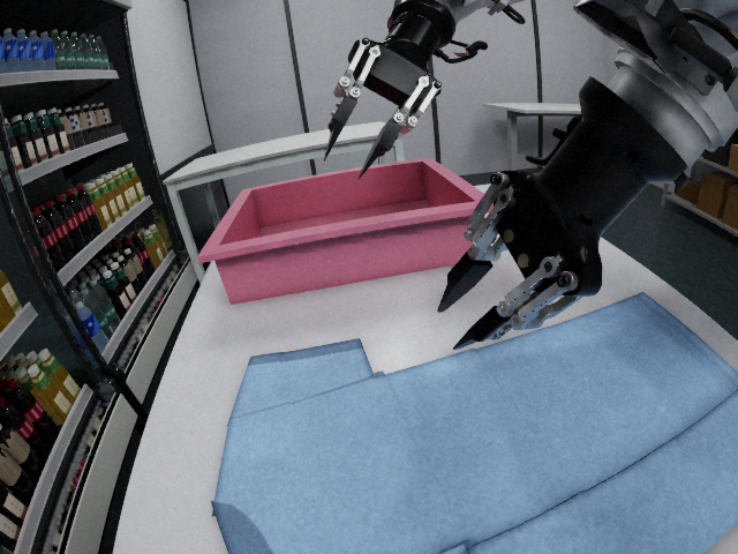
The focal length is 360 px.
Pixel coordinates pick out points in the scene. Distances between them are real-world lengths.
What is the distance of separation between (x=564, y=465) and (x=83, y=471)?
1064mm

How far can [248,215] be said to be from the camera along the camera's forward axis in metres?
0.548

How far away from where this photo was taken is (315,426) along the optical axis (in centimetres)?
24.9

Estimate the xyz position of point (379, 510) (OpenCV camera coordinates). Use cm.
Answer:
(0.7, 14.2, 18.5)

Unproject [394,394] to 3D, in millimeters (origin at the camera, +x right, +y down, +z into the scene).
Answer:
(20, 92, 269)

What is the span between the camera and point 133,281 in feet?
4.303

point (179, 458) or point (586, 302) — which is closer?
point (179, 458)

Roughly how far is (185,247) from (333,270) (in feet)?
5.312

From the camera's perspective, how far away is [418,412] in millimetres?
249

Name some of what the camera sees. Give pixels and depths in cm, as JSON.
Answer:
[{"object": "tub", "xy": [343, 227], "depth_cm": 38.0}, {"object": "table", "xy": [317, 148], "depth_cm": 157.1}]

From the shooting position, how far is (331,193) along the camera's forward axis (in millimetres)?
616

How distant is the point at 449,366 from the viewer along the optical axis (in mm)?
285

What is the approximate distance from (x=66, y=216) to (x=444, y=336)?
1296mm

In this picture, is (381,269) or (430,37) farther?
(381,269)

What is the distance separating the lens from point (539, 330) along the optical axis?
30.4cm

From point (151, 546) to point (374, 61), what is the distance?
1.390 feet

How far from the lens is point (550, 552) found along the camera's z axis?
0.138 meters

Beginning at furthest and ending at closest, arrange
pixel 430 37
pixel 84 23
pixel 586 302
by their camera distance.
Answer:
1. pixel 84 23
2. pixel 586 302
3. pixel 430 37
